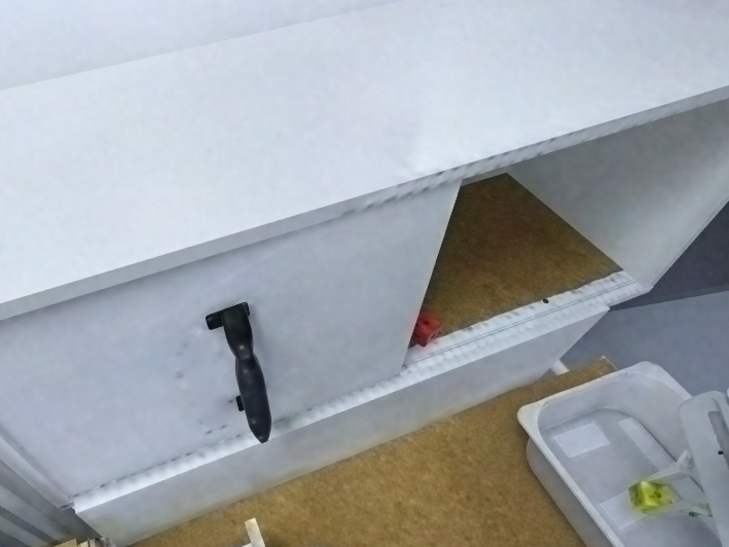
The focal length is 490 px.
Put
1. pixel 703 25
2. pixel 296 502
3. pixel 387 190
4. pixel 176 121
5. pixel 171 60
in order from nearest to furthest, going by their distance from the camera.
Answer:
pixel 387 190, pixel 176 121, pixel 171 60, pixel 703 25, pixel 296 502

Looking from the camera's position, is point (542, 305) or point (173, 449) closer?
point (173, 449)

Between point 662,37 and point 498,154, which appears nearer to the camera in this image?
point 498,154

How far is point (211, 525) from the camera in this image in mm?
781

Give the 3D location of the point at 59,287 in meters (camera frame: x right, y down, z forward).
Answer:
(-0.230, 0.010, 0.326)

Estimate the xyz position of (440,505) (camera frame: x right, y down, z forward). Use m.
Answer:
(0.122, 0.403, 0.870)

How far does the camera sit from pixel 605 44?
652 millimetres

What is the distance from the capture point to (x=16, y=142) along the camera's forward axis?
44.0 cm

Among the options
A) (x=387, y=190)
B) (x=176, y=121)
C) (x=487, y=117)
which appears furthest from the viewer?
(x=487, y=117)

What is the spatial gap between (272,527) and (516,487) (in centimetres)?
43.1

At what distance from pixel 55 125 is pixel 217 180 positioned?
0.687 feet

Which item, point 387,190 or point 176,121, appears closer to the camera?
point 387,190

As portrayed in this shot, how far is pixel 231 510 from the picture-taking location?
804mm

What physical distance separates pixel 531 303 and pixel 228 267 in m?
0.61

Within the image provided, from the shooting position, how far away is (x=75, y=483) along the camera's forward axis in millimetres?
541

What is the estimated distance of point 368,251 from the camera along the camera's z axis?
50.4 cm

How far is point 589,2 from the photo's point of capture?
0.74m

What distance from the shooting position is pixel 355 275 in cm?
52.1

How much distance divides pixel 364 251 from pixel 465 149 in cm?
12.8

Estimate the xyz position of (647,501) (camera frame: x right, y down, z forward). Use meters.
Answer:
(0.372, 0.316, 0.759)

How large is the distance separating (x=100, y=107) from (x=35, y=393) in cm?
31.3

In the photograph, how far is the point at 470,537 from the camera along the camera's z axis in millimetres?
843

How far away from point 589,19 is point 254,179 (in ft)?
1.64
